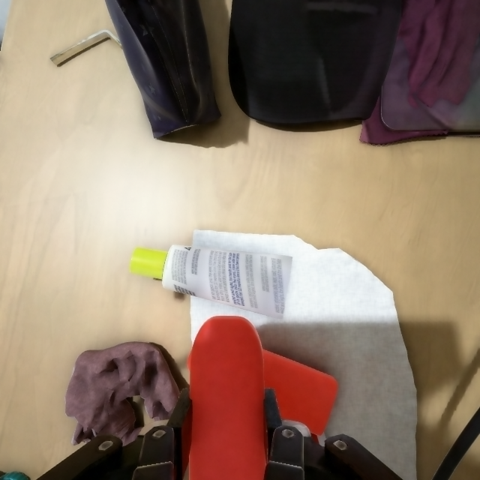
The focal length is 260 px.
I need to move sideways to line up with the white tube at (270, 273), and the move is 0.031 metres right.
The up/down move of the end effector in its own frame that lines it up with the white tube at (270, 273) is 0.072 metres up.
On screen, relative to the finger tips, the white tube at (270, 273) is higher.
